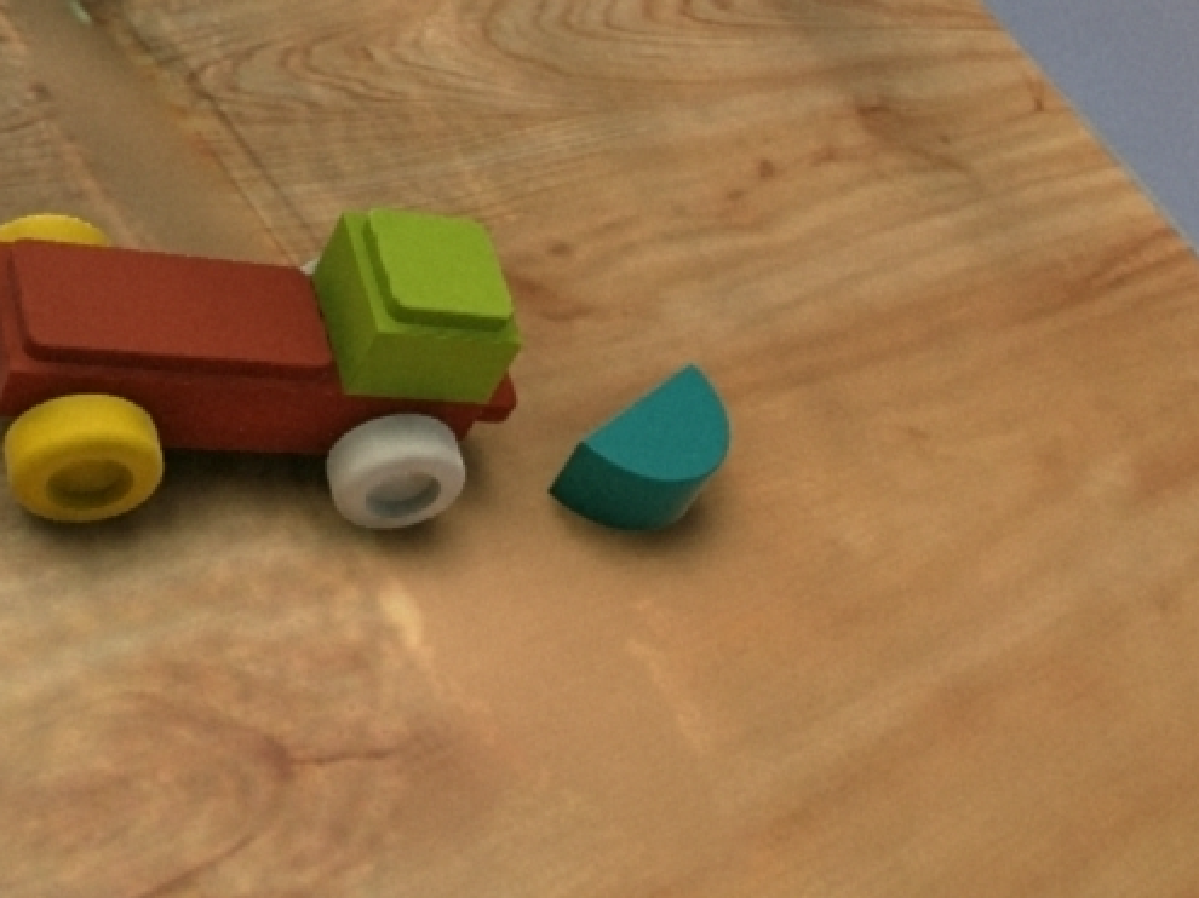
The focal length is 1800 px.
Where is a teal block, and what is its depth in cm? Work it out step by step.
Pixel: (638, 494)
Edge pixels: (614, 416), (682, 513)
Size in the image = √((682 - 614)² + (513 - 416)²) = 118 px
Actual size ≈ 2.9 cm
Depth = focal length × actual size / size in the image = 1800 × 2.9 / 118 = 44.2 cm
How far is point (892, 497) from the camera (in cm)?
47.7
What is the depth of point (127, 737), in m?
0.327
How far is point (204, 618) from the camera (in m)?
0.350
